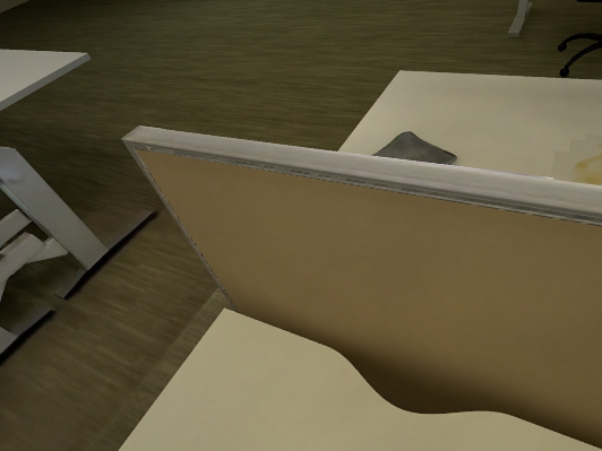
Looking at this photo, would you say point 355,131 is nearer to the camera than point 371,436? no
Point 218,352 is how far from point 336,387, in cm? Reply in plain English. 20.3cm
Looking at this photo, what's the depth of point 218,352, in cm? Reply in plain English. I'd say 61.7cm.
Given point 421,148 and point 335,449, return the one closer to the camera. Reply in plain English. Point 335,449, it seems.
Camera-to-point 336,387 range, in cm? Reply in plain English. Somewhere near 52.7cm.
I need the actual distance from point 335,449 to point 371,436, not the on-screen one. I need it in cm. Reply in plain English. 4.9cm
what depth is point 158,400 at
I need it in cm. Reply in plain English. Roughly 58.1cm from the viewpoint.
